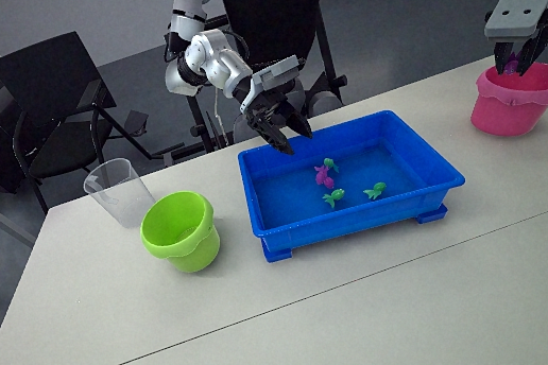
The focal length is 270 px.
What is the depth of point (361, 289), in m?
0.37
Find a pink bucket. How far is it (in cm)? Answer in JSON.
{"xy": [511, 115], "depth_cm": 46.0}
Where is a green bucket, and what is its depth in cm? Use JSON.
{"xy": [181, 213], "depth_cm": 48.1}
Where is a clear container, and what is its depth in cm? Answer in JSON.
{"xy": [133, 193], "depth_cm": 50.6}
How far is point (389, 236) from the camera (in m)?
0.41
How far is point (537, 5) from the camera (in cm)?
31.6
